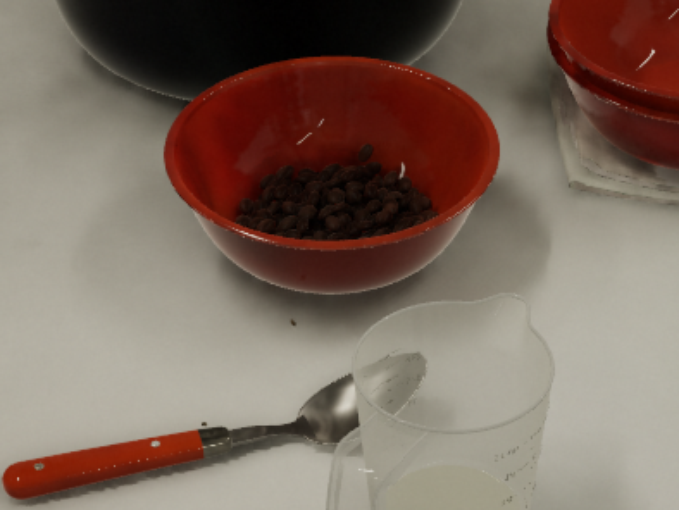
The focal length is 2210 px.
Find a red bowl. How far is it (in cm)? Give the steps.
Pixel: (405, 128)
Endpoints: (168, 175), (494, 175)
Apparent size = 494 - 168 = 326 px
Physical size ≈ 15.5 cm
Depth = focal length · physical size / apparent size = 2210 · 15.5 / 326 = 105.1 cm
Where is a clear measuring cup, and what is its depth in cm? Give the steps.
Pixel: (479, 422)
Endpoints: (357, 403), (547, 403)
Apparent size = 547 - 357 = 190 px
Physical size ≈ 7.6 cm
Depth = focal length · physical size / apparent size = 2210 · 7.6 / 190 = 88.4 cm
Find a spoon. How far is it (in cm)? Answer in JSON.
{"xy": [68, 471], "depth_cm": 95.5}
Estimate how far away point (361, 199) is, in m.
1.114
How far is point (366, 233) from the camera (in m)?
1.096
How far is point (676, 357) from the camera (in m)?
1.039
